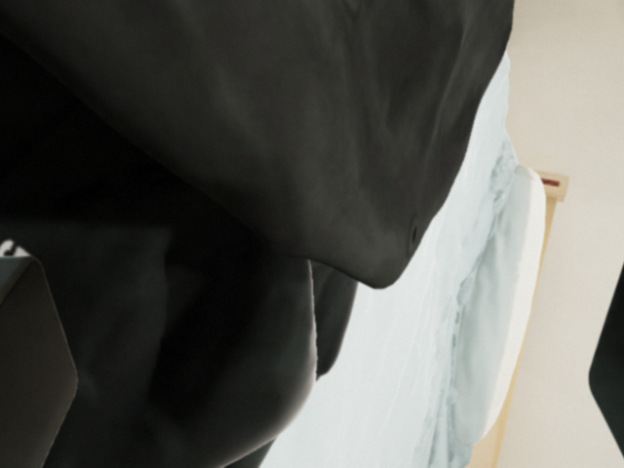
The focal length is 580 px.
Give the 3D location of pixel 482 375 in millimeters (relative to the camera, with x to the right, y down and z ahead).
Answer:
(355, 296, 1215)

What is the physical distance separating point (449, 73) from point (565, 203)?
184.6 centimetres

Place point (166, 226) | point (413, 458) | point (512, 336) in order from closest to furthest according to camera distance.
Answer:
1. point (166, 226)
2. point (413, 458)
3. point (512, 336)

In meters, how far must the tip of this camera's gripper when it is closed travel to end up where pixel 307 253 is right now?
0.010

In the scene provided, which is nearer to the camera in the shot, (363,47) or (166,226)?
(363,47)

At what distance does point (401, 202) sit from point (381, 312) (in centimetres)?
44.2

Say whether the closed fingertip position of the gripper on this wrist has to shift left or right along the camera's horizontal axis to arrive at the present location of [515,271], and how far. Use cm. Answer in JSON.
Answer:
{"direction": "right", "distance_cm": 42.6}

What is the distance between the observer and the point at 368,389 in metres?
0.542

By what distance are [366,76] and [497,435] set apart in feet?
5.467

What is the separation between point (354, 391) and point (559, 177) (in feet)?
4.557

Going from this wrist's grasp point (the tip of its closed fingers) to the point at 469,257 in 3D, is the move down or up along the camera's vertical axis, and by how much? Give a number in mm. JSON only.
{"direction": "down", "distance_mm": 38}

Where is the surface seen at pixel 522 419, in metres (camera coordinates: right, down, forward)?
(0.612, 0.541, 1.695)

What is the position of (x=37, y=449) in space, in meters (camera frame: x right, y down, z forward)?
(-0.031, 0.024, 0.066)

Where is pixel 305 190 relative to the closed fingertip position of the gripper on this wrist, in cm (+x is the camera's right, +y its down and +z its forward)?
(-0.3, -1.3, 0.2)

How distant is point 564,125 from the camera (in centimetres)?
185.0

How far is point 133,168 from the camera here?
14.8 cm

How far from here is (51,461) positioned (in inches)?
4.95

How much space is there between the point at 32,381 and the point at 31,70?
0.083 m

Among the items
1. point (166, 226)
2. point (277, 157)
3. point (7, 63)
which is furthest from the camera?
point (166, 226)

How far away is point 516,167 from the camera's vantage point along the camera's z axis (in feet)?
4.222

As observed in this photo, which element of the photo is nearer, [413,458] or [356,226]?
[356,226]

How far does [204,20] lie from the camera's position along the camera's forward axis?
2.42 inches

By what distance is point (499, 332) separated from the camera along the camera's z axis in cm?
121.7

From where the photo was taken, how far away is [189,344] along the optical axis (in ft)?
0.478

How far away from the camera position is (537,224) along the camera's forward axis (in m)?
1.247

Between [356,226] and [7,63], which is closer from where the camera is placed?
[356,226]

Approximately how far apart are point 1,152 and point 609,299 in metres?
1.842
